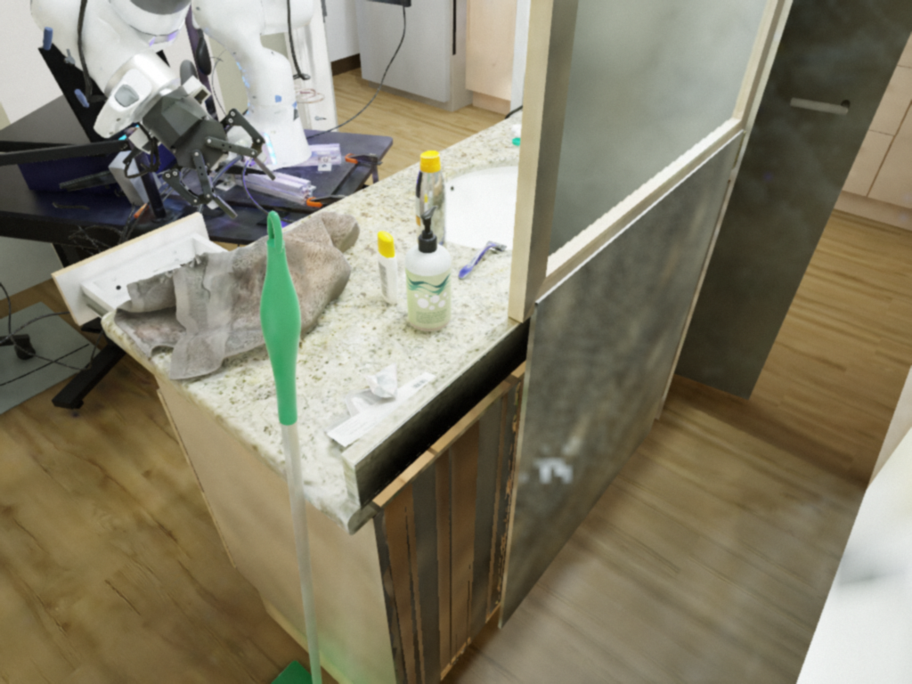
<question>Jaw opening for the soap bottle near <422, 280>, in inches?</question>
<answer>Approximately 2.6 inches.</answer>
